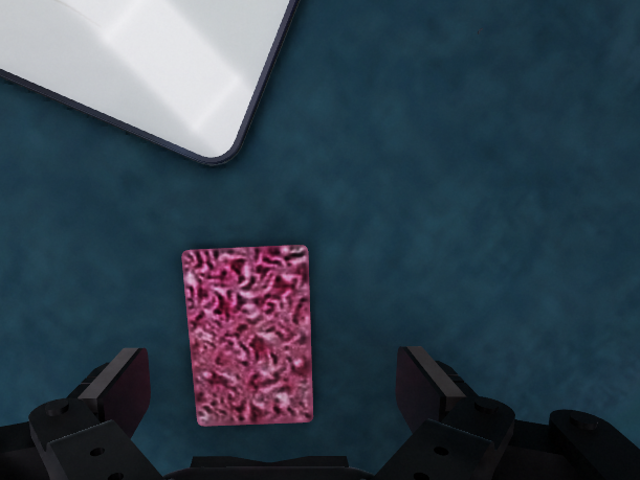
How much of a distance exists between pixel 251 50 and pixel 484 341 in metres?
0.165

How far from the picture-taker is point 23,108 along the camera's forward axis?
0.169 m

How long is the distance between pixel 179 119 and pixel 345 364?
0.133 metres

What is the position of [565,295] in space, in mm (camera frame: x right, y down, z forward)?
(110, 27, 206)

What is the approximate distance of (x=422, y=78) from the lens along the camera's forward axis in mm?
187

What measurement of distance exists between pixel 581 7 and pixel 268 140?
13.6 centimetres

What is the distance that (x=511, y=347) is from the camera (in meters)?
0.207

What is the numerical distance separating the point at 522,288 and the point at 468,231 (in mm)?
37

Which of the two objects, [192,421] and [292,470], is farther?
[192,421]

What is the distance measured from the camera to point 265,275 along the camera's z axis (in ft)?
0.614

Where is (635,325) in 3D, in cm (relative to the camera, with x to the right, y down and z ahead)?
(14.4, 4.2, 21.2)

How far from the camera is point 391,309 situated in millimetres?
199

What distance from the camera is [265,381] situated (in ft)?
0.636

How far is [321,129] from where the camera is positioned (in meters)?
0.185

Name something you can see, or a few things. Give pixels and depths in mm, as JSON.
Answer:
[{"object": "pink card", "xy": [257, 312], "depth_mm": 189}]

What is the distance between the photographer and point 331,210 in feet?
0.622
